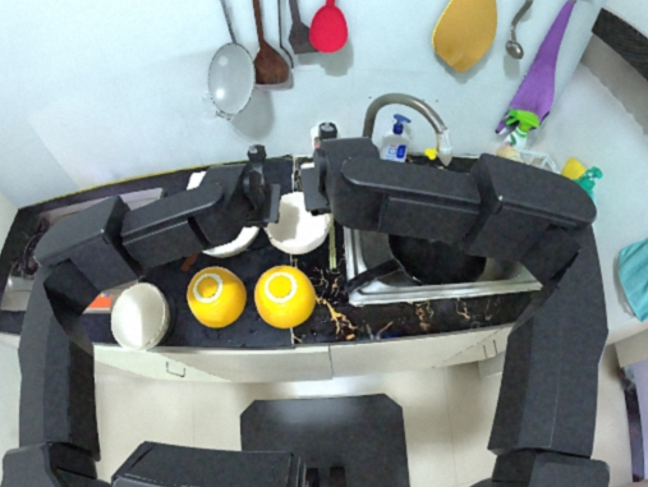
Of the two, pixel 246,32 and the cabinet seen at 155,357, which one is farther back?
Looks like the cabinet seen at 155,357.

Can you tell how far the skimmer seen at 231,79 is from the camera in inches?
Around 25.6 inches.

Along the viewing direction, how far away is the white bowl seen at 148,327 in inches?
Close to 25.3 inches.

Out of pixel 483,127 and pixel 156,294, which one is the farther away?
Pixel 483,127 is deeper.

